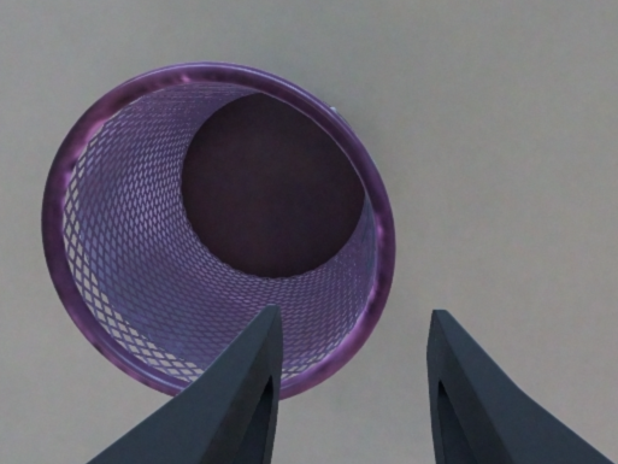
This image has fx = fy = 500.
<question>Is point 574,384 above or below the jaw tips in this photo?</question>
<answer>Point 574,384 appears below the jaw tips in the photo.</answer>
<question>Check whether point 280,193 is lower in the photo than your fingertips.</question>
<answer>No.</answer>
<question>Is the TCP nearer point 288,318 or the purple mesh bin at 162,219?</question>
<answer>Weighing point 288,318 against the purple mesh bin, the one closer to the hand is point 288,318.</answer>
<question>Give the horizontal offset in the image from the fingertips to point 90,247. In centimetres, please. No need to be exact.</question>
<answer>Measured left/right from the fingertips, point 90,247 sits 8 cm to the left.</answer>
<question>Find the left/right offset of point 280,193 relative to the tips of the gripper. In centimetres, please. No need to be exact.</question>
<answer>The left/right gap between the gripper fingers and point 280,193 measures 3 cm to the left.</answer>
